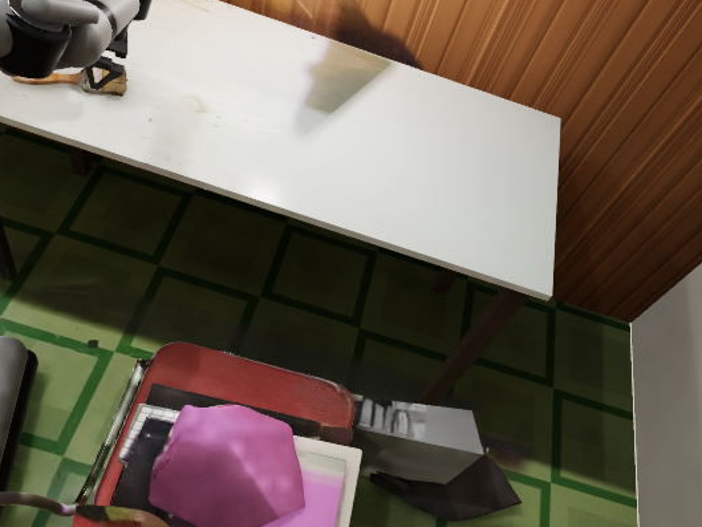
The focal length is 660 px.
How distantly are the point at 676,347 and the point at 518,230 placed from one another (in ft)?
2.832

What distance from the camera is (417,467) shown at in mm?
1563

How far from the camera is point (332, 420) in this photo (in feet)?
4.214

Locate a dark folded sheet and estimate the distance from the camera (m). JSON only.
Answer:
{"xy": [474, 483], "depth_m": 1.650}

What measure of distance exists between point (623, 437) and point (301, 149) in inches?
50.85

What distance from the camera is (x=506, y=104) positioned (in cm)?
150.3

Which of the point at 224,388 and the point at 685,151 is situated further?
the point at 685,151

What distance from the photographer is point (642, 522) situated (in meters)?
1.735

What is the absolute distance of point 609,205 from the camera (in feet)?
5.784

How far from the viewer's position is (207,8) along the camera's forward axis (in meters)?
1.450

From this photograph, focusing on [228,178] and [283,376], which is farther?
[283,376]

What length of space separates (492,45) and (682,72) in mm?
406

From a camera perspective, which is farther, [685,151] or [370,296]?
[370,296]

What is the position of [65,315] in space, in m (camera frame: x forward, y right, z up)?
(1.712, -0.745, -0.135)

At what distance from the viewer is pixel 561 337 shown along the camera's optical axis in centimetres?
204.8

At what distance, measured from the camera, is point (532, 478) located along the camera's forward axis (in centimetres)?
175.8

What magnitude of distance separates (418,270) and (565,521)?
0.817 metres

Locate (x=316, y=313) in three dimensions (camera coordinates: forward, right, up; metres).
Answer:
(1.891, -0.100, -0.145)
